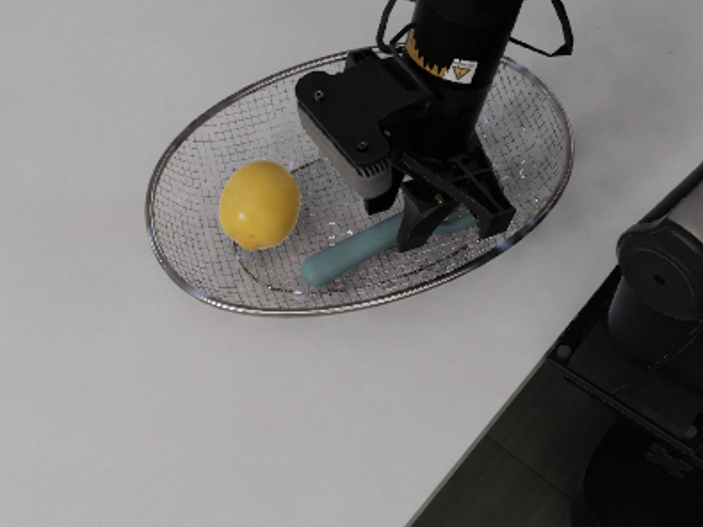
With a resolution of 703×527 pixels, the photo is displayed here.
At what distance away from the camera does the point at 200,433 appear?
589mm

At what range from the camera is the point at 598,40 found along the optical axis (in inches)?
29.06

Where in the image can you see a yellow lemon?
(250, 193)

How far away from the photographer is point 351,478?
1.847 feet

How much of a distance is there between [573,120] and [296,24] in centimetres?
26.4

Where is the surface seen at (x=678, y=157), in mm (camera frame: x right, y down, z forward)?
(257, -83, 669)

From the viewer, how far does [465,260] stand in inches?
25.18

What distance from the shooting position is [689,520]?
1.06 metres

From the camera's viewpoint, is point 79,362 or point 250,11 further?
point 250,11

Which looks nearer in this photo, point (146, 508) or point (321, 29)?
point (146, 508)

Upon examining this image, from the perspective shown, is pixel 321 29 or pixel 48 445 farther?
pixel 321 29

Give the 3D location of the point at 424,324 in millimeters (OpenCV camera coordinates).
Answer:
(53, 45, 616)

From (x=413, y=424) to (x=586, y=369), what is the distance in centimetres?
12.1

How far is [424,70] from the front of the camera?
49.3cm

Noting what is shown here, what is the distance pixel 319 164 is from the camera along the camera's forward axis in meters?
0.70

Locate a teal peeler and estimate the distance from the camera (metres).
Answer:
[372,237], 0.619 metres

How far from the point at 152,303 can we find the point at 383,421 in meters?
0.20

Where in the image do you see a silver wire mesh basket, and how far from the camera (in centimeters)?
(241, 310), 55.9 centimeters

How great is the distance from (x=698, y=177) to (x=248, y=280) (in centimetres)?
33.2

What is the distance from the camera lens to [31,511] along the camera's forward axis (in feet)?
1.88
